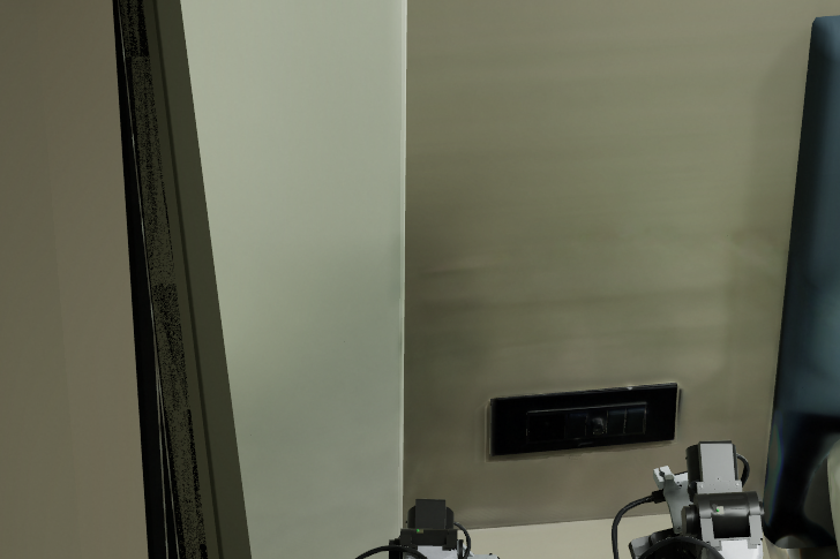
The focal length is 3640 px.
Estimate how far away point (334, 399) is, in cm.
429.0
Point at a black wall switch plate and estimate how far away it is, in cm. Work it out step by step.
Location: (636, 425)
Edge pixels: (490, 427), (676, 411)
Apparent size = sqrt((676 - 490)^2 + (427 - 411)^2) = 187 px
Physical size: about 23.2 cm
Depth = focal length * physical size / apparent size = 3640 * 23.2 / 187 = 451.6 cm
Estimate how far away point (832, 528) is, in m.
4.659
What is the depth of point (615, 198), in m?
4.248
